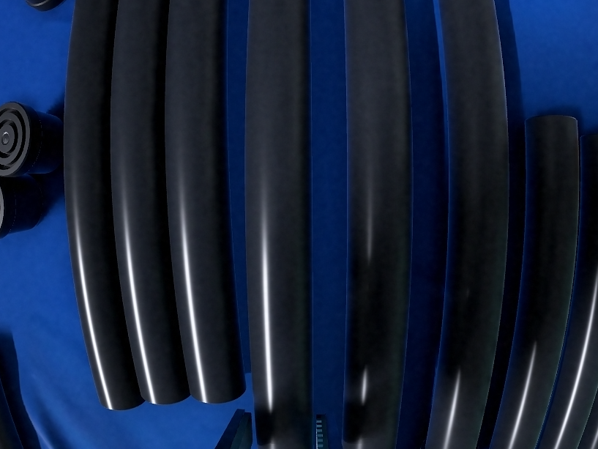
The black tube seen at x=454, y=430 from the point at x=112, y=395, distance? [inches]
5.9 in
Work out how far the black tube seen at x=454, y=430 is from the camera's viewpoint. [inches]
5.3 in
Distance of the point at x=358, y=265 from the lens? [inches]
5.2 in
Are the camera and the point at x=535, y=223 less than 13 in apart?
yes
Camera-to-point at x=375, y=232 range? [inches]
5.0 in
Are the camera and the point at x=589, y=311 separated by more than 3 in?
yes
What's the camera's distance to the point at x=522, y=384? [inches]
5.4 in
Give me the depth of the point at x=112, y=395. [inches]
5.5 in
